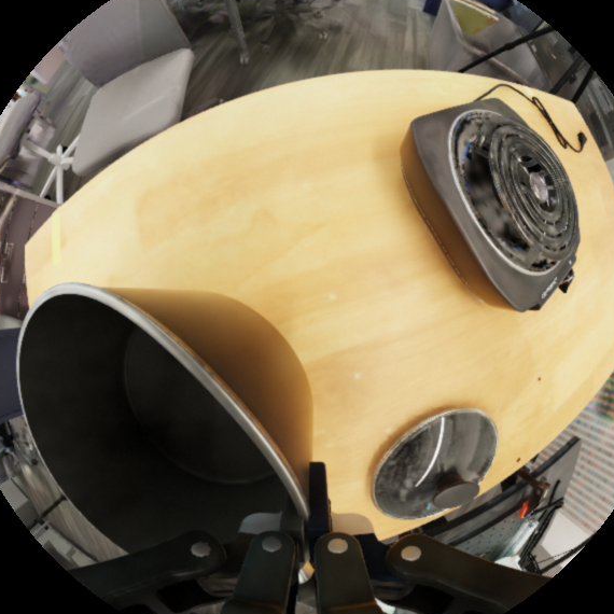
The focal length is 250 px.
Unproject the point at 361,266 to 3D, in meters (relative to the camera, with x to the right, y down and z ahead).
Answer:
(0.049, -0.036, 0.219)

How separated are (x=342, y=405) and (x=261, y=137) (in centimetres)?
27.9

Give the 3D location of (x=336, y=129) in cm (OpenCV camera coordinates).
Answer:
(3.0, -18.3, 21.4)

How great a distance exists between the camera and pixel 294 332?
222 mm

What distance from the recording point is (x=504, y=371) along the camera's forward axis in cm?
22.2

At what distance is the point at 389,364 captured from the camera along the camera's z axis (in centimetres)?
22.2

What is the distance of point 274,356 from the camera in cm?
10.9

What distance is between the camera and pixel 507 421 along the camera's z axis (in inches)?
8.85

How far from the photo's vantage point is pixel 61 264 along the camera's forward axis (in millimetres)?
221

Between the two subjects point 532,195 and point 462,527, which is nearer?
point 532,195

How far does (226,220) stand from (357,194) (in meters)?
0.125

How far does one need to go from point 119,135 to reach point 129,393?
83.7cm

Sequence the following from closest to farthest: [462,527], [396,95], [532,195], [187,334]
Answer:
[187,334]
[532,195]
[396,95]
[462,527]

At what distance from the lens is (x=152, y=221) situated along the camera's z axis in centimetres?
21.9

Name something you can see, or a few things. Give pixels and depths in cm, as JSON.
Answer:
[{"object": "glass lid", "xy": [404, 491], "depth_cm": 20.3}, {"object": "black electric stove", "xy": [447, 156], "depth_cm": 15.2}]

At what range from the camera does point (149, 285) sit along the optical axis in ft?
0.726

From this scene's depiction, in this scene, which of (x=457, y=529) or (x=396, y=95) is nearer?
(x=396, y=95)

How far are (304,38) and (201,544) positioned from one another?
74.56 inches
